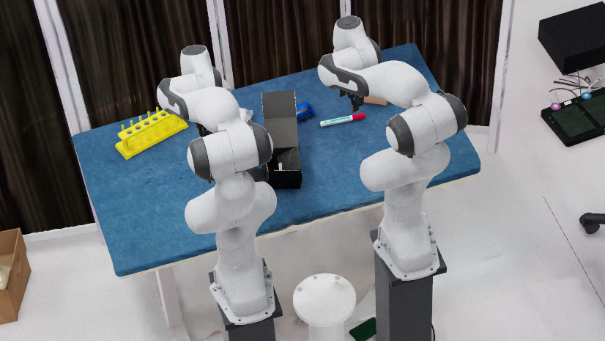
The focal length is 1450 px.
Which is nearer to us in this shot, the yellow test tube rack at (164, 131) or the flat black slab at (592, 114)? yellow test tube rack
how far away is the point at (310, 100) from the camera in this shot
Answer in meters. 4.75
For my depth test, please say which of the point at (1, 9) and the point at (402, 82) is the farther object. point at (1, 9)
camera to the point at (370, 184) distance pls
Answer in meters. 4.01
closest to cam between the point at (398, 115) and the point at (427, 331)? point at (398, 115)
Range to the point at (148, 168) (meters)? 4.59
